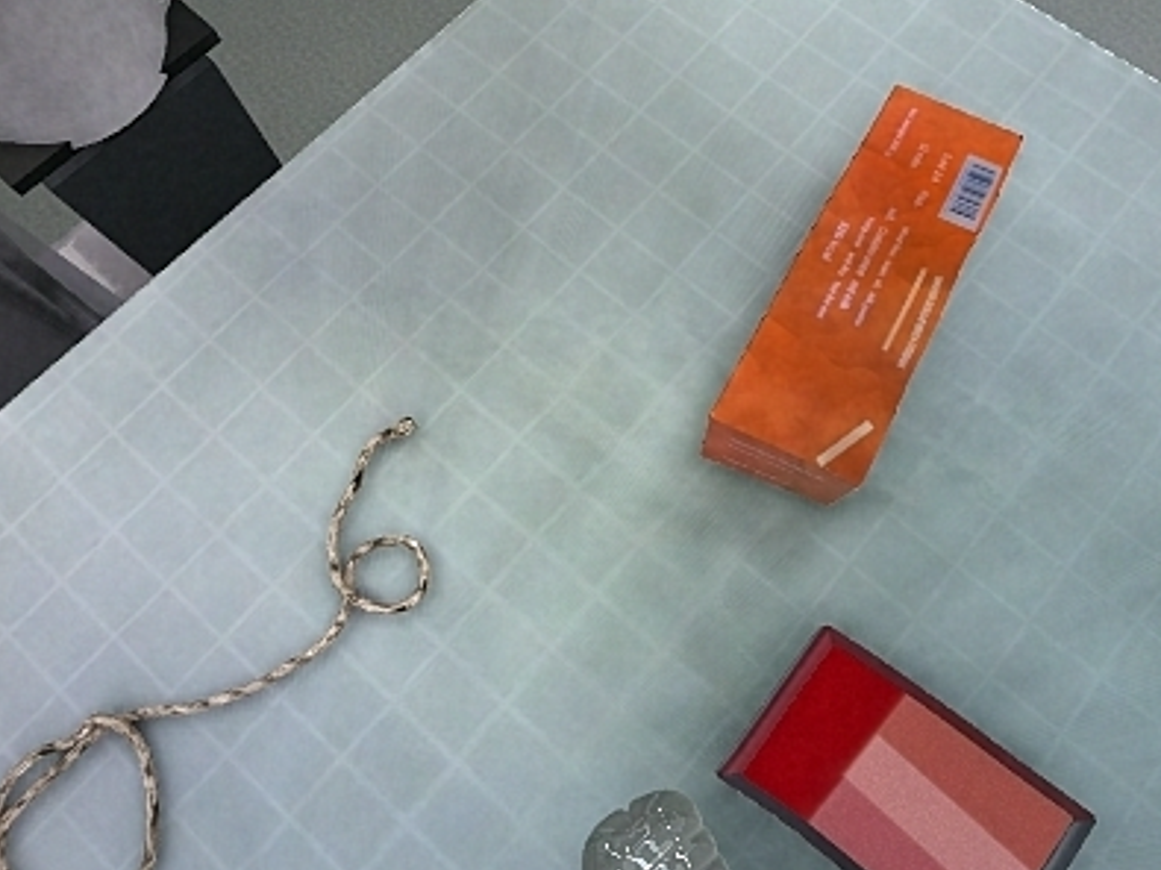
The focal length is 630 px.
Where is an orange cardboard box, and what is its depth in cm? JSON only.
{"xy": [824, 412], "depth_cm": 32.3}
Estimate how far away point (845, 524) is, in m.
0.359
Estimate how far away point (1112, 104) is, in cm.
41.8
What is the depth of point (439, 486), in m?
0.367
